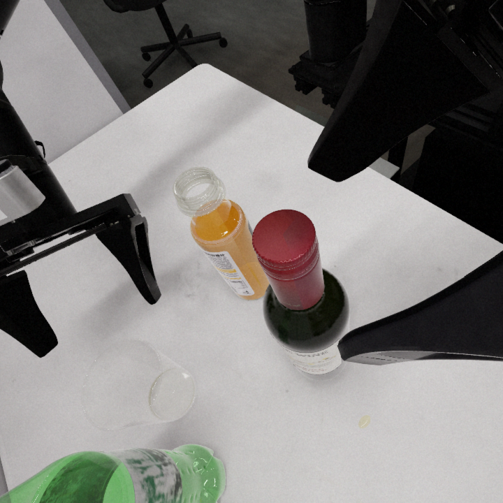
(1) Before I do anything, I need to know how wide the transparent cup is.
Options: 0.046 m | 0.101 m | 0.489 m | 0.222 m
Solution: 0.101 m
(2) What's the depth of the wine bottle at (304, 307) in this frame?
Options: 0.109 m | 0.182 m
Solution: 0.182 m
